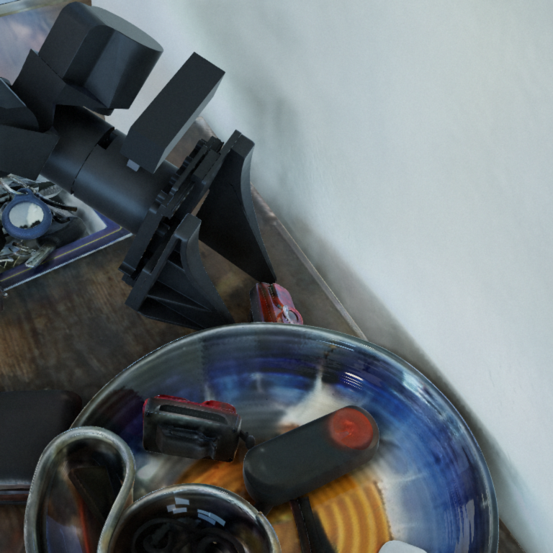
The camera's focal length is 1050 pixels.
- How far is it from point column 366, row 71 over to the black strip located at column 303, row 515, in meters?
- ~0.280 m
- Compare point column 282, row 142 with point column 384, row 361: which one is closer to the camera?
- Point column 384, row 361
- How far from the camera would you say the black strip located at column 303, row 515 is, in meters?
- ~0.655 m
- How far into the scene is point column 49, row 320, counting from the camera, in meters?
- ~0.789 m
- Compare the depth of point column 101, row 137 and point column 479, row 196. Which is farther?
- Point column 101, row 137
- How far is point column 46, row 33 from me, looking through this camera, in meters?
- ~2.404 m
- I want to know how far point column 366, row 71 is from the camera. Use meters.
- ~0.653 m
